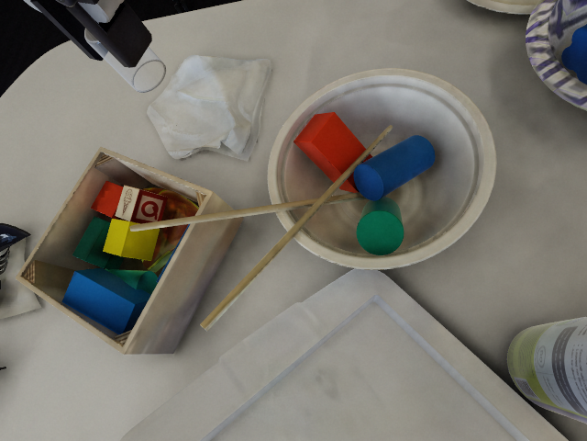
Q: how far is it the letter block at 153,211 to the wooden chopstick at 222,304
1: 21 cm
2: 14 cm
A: 2
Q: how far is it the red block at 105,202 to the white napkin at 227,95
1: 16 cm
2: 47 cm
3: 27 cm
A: 1
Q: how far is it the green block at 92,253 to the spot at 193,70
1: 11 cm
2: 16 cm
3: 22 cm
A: 3
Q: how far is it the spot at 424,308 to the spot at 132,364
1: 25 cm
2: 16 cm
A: 1
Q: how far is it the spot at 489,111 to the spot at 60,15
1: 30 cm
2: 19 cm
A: 1
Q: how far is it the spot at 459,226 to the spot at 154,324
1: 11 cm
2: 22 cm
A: 2
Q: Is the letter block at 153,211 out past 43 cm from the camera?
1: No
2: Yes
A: 1
